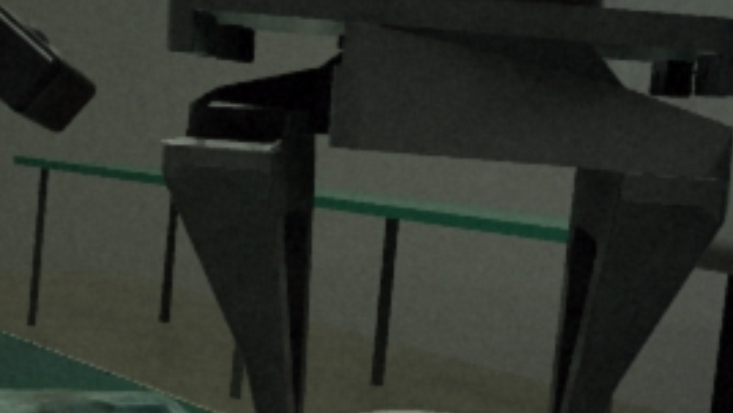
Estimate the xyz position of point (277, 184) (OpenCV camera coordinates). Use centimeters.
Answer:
(-1.6, -0.4, 20.6)

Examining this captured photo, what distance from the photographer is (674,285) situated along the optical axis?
0.200 m

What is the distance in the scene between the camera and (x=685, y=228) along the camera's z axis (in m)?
0.195

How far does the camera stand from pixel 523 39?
193mm

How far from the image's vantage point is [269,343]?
214 mm

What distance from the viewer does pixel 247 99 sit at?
245mm

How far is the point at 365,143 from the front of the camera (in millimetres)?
196

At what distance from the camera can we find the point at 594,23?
7.57 inches

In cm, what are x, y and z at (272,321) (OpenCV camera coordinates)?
(-1.8, 2.2, 21.2)

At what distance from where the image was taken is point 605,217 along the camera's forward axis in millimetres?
205

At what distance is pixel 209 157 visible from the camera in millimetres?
198

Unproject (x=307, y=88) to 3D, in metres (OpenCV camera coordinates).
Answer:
(-0.013, -0.026, 0.250)
